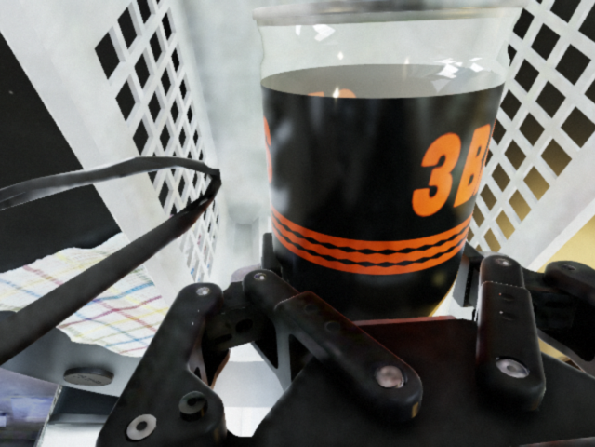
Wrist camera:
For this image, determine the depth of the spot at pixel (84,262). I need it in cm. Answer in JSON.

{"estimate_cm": 34.1}

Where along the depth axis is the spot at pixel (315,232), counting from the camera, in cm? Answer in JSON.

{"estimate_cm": 10.6}

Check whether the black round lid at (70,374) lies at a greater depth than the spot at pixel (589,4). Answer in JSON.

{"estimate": true}

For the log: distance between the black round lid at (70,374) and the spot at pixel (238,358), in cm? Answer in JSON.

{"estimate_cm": 49.2}

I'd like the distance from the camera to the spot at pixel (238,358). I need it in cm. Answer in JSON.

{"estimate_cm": 25.6}

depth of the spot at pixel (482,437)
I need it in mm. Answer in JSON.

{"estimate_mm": 65}

